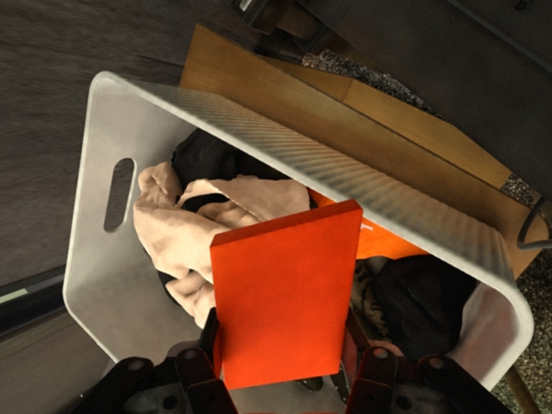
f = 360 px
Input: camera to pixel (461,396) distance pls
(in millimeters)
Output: 114 mm
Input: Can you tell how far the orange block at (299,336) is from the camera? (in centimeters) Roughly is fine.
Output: 16 cm
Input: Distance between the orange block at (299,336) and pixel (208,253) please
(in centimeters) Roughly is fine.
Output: 16 cm
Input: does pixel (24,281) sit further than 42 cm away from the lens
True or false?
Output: true
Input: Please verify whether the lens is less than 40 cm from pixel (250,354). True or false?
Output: true
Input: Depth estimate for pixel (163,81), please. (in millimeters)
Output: 715 mm
